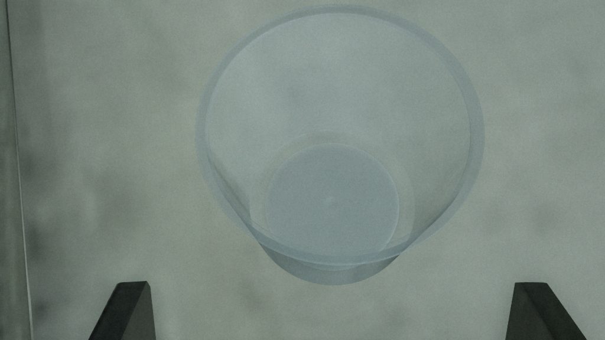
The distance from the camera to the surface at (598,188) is 0.19 meters.
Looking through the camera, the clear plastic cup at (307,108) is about 0.19 meters away.
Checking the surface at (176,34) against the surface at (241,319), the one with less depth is the surface at (241,319).
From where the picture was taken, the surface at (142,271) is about 0.19 meters away.
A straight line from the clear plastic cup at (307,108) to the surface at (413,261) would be 0.06 meters long.
